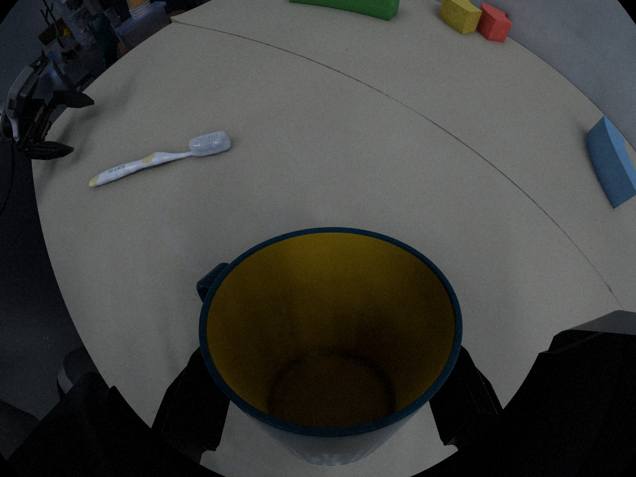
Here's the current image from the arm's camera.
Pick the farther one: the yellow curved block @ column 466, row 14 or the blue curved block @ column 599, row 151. The yellow curved block.
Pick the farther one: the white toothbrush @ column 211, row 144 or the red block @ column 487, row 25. The red block.
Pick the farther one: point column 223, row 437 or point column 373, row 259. Point column 223, row 437.
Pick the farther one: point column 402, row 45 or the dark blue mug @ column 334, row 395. Point column 402, row 45.
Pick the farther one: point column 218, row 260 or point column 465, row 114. Point column 465, row 114.
